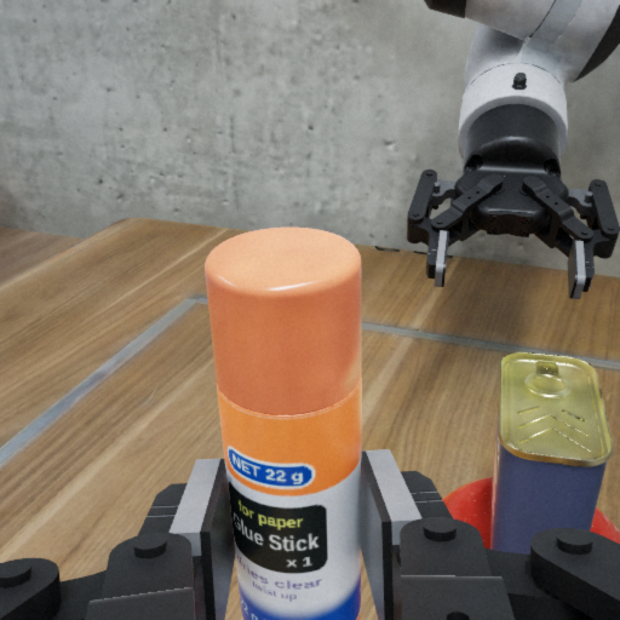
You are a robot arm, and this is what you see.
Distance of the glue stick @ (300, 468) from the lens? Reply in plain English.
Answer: The glue stick @ (300, 468) lies at roughly 5 inches from the camera.
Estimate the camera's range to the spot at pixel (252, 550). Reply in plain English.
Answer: From the viewpoint of this photo, the spot at pixel (252, 550) is 6 inches away.
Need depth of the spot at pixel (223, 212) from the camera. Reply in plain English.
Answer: From the lens, the spot at pixel (223, 212) is about 42 inches away.
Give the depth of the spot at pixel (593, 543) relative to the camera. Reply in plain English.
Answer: Along the camera's viewing axis, the spot at pixel (593, 543) is 4 inches out.
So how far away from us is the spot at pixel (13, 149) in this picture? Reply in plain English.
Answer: From the viewpoint of this photo, the spot at pixel (13, 149) is 46 inches away.
